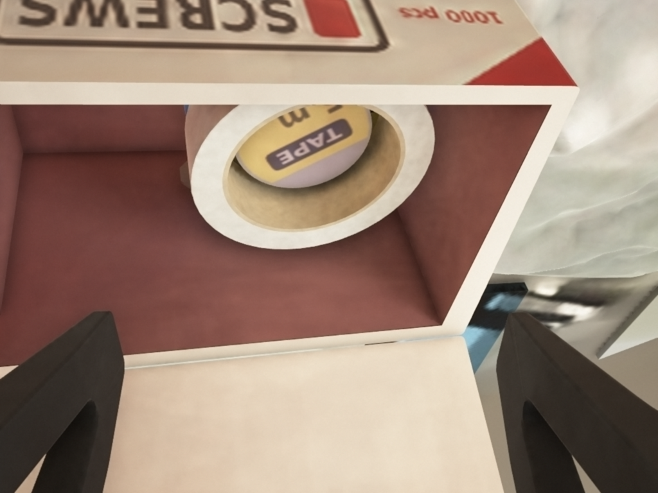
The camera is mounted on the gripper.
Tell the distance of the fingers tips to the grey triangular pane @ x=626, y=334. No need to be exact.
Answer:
Around 14 inches.
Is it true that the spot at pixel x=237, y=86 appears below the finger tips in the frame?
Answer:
No.
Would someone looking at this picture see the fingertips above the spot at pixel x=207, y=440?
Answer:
Yes.
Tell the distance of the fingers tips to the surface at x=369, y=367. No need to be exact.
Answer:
Around 3 inches.
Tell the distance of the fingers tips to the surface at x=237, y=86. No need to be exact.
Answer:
Around 2 inches.
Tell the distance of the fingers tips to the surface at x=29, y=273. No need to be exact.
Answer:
Around 4 inches.
